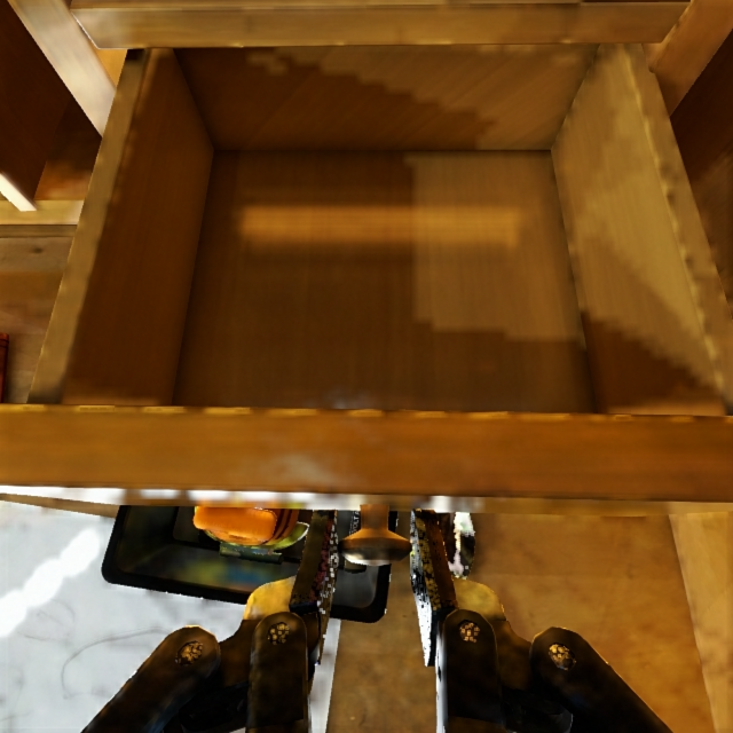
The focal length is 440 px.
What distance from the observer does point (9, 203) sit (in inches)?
8.90

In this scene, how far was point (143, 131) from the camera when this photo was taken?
158 millimetres

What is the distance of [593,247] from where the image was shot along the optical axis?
0.598 feet

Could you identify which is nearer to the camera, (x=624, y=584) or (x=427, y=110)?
(x=427, y=110)

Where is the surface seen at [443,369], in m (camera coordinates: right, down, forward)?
(0.032, 0.001, 0.185)

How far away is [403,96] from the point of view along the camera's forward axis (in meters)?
0.200

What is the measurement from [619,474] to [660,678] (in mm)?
290

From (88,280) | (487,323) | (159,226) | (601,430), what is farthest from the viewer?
(487,323)

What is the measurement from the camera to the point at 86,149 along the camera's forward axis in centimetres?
23.6

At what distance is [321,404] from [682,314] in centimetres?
12.6

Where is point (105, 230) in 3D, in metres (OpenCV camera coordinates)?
(-0.080, -0.042, 0.136)

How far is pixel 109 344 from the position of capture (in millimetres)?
138

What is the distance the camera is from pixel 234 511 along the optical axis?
25.5 centimetres

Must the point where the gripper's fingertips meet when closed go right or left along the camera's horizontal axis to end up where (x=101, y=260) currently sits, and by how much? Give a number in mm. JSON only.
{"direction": "left", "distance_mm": 82}

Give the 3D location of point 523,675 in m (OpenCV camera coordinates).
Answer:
(0.034, 0.067, 0.097)

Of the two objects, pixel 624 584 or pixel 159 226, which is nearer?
pixel 159 226

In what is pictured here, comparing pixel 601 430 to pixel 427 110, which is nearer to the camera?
pixel 601 430

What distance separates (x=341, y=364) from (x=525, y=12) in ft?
0.442

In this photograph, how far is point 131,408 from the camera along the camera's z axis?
0.357 feet

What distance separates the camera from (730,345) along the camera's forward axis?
0.120 m

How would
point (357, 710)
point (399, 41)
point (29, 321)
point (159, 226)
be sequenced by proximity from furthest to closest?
point (29, 321)
point (357, 710)
point (159, 226)
point (399, 41)

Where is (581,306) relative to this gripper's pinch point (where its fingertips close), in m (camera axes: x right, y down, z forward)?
(0.091, -0.080, 0.047)

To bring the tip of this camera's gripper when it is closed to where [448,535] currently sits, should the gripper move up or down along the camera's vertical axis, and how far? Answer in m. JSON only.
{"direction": "down", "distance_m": 0.066}

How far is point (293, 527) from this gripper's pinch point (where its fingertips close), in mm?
143

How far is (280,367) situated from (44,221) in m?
0.165

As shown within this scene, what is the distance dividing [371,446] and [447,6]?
5.39 inches

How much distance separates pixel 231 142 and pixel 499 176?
0.136 metres
